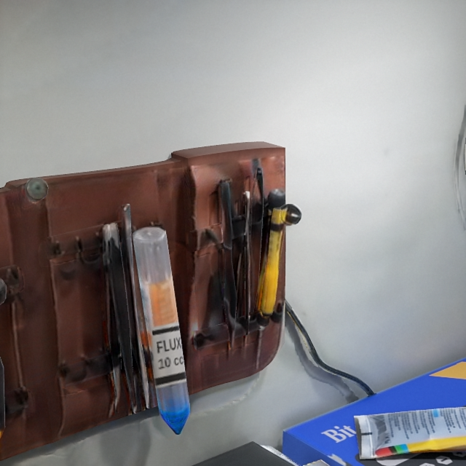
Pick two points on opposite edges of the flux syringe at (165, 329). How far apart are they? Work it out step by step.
Actual size ≈ 1.8 cm
Edge pixels: (147, 332), (178, 328)
Size in the image = √((178 − 147)² + (332 − 328)²) = 31 px
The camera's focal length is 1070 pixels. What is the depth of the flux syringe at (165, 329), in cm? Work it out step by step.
Depth = focal length × actual size / size in the image = 1070 × 1.8 / 31 = 62.1 cm
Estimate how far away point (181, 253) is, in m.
0.62
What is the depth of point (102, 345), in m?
0.60
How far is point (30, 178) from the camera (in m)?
0.55
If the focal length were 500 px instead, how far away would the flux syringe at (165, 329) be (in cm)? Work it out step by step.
Depth = focal length × actual size / size in the image = 500 × 1.8 / 31 = 29.0 cm
